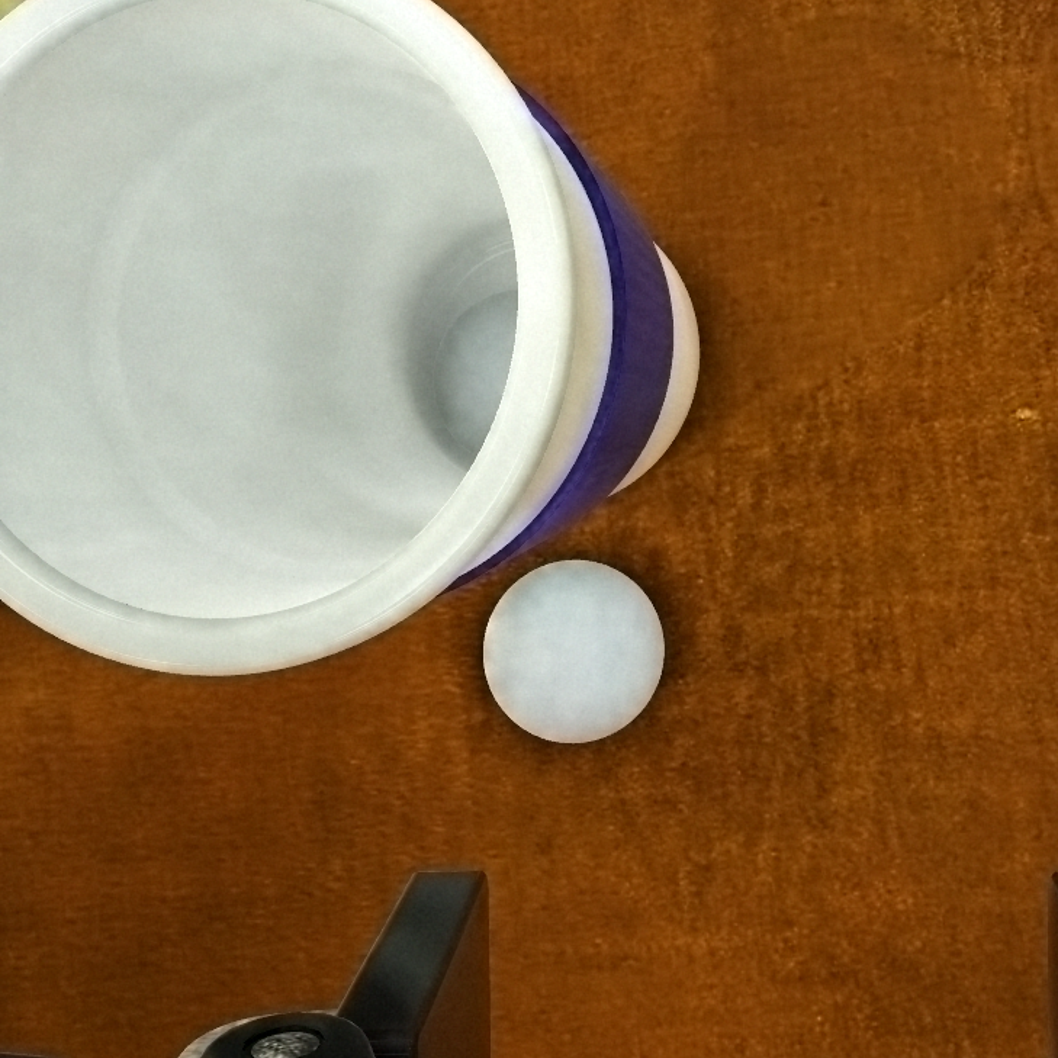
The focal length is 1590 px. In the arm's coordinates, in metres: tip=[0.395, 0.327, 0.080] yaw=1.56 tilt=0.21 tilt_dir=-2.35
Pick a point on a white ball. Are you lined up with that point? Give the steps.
White ball: pixel (556, 648)
Going straight down, the gripper lands at: (881, 731)
Offset right in the picture ≈ -0.060 m
Offset up in the picture ≈ 0.019 m
Picture right, in the arm's axes = (cos(yaw), sin(yaw)) = (cos(1.56), sin(1.56)) = (0.011, 1.000)
Picture up, in the arm's axes = (-sin(yaw), cos(yaw)) = (-1.000, 0.011)
Move = offset right × picture right + offset up × picture up = -0.060 × (0.011, 1.000) + 0.019 × (-1.000, 0.011) = (-0.020, -0.060) m
New position = tip + move = (0.395, 0.327) + (-0.020, -0.060) = (0.375, 0.267) m
Distance to move = √((-0.020)² + (-0.060)²) = 0.063 m
Lined up (within 0.02 m)? 0.063 ≥ 0.02, so no
